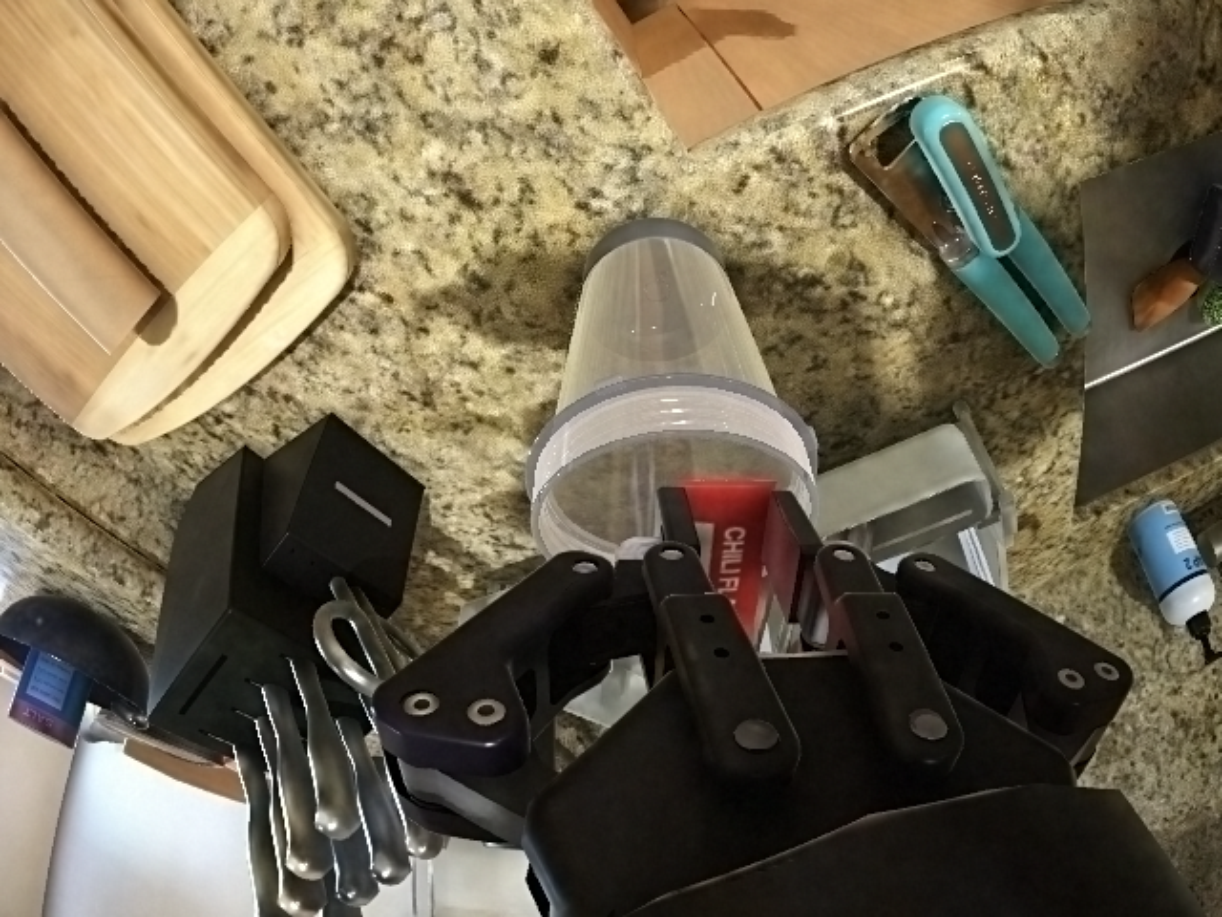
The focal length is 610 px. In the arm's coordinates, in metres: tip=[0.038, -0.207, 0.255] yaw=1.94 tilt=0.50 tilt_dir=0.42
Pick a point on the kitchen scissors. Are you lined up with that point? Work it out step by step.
Kitchen scissors: pixel (359, 612)
Going straight down, the gripper lands at: (678, 239)
Error right in the picture ≈ -0.170 m
Error up in the picture ≈ -0.157 m
Picture right, in the arm's axes = (cos(yaw), sin(yaw)) = (cos(1.94), sin(1.94)) = (-0.361, 0.933)
Picture up, in the arm's axes = (-sin(yaw), cos(yaw)) = (-0.933, -0.361)
Move = error right × picture right + error up × picture up = -0.170 × (-0.361, 0.933) + (-0.157) × (-0.933, -0.361) = (0.208, -0.102) m
New position = tip + move = (0.038, -0.207) + (0.208, -0.102) = (0.246, -0.309) m
Distance to move = √(0.208² + (-0.102)²) = 0.232 m
Lined up (within 0.02 m)? 0.232 ≥ 0.02, so no
